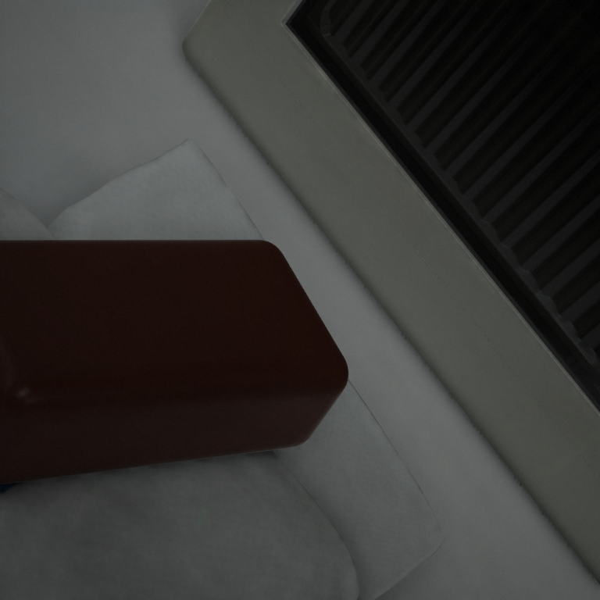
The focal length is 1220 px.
Going by depth from the camera, is the spot at pixel (363, 291) the nearer one relative to the reddish-brown box @ (223, 320)?
Answer: No.
Out of the spot at pixel (378, 269) and the spot at pixel (377, 546), which one is the farther away?
Answer: The spot at pixel (378, 269).
Where along the depth axis is the spot at pixel (331, 361), counting from the camera?
Answer: 317 millimetres.
Work out which of the spot at pixel (142, 451) and the spot at pixel (439, 312) is closer to the camera.
Answer: The spot at pixel (142, 451).
At what distance from the camera does the spot at pixel (138, 321) appear?
Answer: 295 millimetres.
distance the spot at pixel (439, 312) and the reddish-brown box @ (223, 320)
Answer: 172 millimetres.
